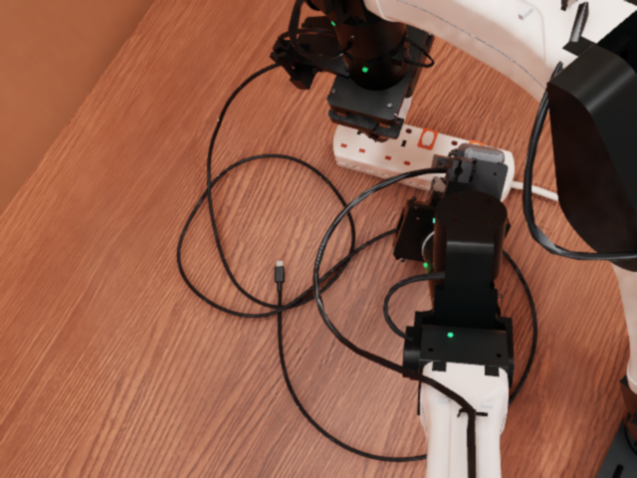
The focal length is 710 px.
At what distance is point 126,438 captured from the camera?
756mm

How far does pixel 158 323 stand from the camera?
2.610ft

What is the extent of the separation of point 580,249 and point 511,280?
0.082m

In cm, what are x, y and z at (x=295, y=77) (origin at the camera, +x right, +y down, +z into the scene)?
(-2.2, -15.0, 65.5)

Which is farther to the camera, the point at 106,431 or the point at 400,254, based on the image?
the point at 106,431

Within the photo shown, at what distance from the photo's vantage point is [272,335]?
2.533 ft

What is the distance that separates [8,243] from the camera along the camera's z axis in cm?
85.8

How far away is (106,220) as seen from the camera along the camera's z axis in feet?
2.787

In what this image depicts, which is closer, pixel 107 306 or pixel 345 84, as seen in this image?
pixel 345 84

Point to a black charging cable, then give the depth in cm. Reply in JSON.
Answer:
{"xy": [211, 184], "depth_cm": 84.0}

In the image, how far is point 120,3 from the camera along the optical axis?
89.6 cm

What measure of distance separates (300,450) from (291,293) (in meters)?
0.168

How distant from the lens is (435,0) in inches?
16.07

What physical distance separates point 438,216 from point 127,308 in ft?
1.338

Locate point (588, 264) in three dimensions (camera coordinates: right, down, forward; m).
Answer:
(0.286, 0.027, 0.749)

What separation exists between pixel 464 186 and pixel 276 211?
255 mm

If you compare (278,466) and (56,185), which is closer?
(278,466)

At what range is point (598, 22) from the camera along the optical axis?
338mm
